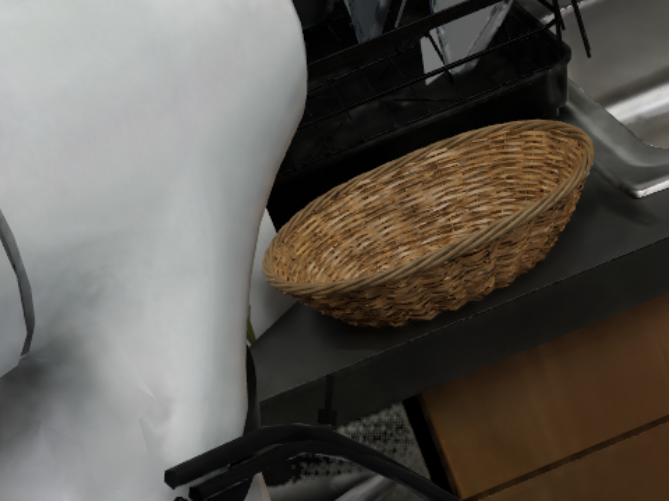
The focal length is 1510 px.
Estimate the true distance between the spot at column 24, row 82 and the brown wicker basket at column 453, row 205. Answer in cm. -> 69 cm
Need the closer of the spot at column 24, row 82 and the spot at column 622, row 475 to the camera. -> The spot at column 24, row 82
How much farther than the spot at column 172, row 354 is the brown wicker basket at column 453, row 205 from the camera (cm)? -> 64 cm
Estimate the distance from the camera to the spot at column 73, row 2. Answer in cm. -> 38 cm
Measured from the camera, is the spot at column 215, row 174 farther than the black dish rack at column 333, row 60? Yes or no? -> No
Estimate the camera's range to the spot at column 526, row 188. Answer in cm. -> 102 cm
Depth to the spot at column 303, row 484, please. Answer in cm. -> 97 cm
Using depth, how far is the spot at column 215, row 174 from the black dish rack at column 333, row 60 (cm)? -> 68 cm
